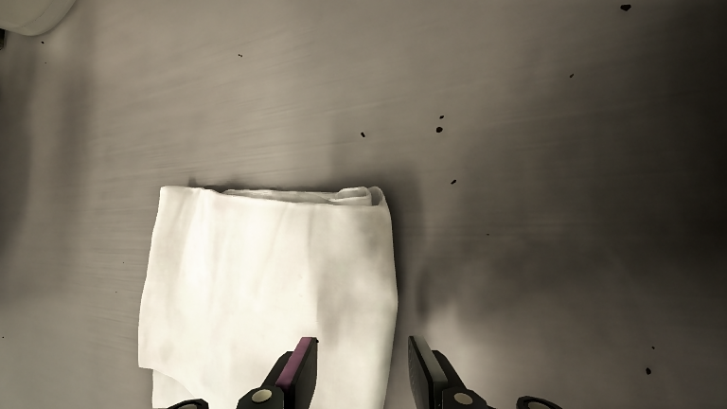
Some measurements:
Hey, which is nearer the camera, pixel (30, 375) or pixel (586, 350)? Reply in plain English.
Pixel (586, 350), I think.
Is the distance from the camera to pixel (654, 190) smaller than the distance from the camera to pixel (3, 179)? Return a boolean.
true
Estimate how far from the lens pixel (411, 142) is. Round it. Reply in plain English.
Roughly 15 cm from the viewpoint.
